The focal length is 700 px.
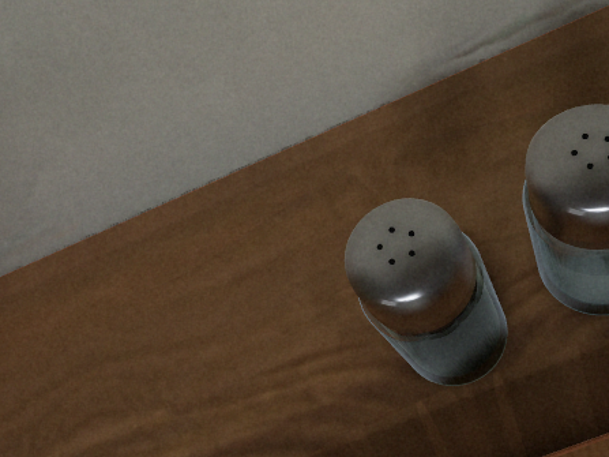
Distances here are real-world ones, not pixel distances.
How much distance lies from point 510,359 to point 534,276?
3.4 centimetres

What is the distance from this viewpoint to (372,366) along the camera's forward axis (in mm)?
276

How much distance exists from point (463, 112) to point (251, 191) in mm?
106

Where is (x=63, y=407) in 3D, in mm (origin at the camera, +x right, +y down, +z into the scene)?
(-107, 79, 322)

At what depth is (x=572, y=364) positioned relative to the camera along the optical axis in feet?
0.813

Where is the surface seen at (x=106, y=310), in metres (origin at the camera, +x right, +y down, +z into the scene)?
(-0.092, 0.038, 0.336)

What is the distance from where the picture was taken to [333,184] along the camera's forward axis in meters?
0.319

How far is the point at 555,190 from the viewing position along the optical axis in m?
0.193

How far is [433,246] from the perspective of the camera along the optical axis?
19.4cm

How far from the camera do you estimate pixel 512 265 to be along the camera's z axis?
271 mm

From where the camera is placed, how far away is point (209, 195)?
343 mm

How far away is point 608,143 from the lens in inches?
7.53

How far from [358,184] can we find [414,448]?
0.116 m

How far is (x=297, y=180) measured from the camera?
1.074 ft

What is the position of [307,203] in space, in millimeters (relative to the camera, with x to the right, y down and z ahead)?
(2, -12, 320)
